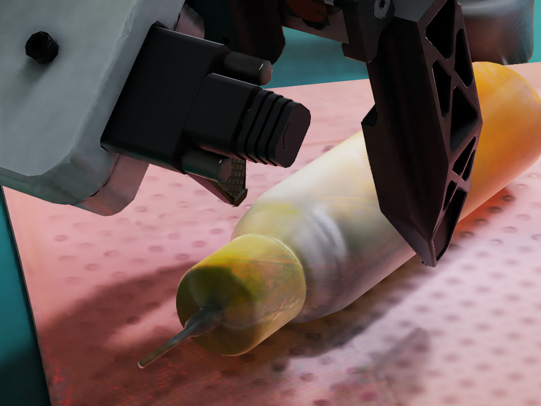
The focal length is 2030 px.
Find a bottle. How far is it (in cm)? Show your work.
Pixel: (316, 265)
Edge pixels: (235, 225), (298, 322)
Size in the image = sqrt((298 - 235)**2 + (322 - 225)**2) = 116 px
Real size ~ 2.6 cm
Depth = focal length * real size / size in the image = 2030 * 2.6 / 116 = 45.5 cm
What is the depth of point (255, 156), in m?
0.34
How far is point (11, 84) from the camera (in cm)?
35.1
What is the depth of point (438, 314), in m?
0.46
